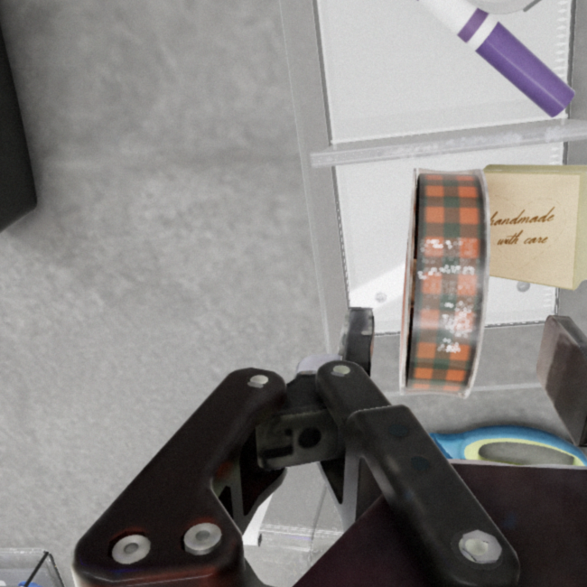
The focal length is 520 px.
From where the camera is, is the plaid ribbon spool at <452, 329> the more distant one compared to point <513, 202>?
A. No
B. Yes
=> A. No
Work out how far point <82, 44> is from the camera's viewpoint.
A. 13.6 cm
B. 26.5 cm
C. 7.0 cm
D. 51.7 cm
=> B. 26.5 cm
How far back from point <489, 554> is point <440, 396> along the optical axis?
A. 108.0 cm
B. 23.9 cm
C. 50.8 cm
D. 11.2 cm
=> B. 23.9 cm
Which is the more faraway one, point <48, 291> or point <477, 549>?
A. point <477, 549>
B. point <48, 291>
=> B. point <48, 291>
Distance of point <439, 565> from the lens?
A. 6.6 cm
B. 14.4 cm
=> A. 6.6 cm
